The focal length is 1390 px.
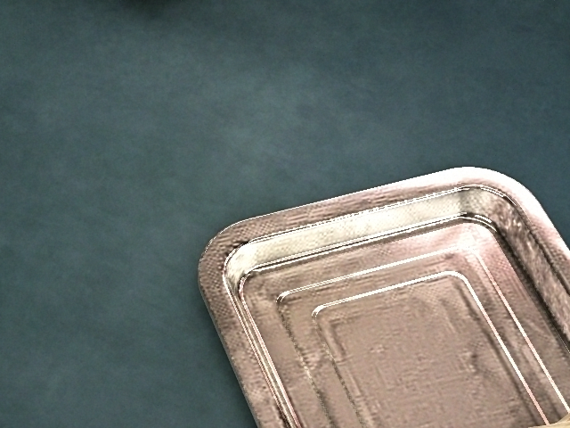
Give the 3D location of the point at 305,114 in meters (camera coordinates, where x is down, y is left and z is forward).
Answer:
(-0.054, -0.011, 0.757)

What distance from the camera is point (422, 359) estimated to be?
65.7 centimetres

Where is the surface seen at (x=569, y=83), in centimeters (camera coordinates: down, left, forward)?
(-7.4, -16.2, 78.9)

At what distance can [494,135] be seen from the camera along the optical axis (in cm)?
75.8

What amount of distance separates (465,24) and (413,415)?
27.4 centimetres

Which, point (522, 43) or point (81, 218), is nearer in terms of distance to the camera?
point (81, 218)

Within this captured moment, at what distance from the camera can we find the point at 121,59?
77.2 centimetres

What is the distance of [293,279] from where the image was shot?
68.2cm

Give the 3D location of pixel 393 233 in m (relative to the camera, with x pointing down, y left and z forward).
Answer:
(0.010, -0.055, 0.704)

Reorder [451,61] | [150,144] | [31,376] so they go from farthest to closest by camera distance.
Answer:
[451,61], [150,144], [31,376]

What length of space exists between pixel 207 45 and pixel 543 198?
8.16 inches

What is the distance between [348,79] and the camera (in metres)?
0.78

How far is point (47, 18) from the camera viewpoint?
788 mm

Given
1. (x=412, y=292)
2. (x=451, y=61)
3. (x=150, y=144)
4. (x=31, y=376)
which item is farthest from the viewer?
(x=451, y=61)

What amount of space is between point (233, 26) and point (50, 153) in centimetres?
14.1

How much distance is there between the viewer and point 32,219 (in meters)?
0.69

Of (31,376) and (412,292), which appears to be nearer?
(31,376)

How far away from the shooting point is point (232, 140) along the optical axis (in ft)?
2.43

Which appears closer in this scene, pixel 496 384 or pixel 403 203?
pixel 496 384

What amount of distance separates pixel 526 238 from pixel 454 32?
0.545ft

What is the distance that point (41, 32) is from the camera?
0.78m

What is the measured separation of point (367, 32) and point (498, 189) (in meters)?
0.15

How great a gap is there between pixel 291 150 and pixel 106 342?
156 millimetres
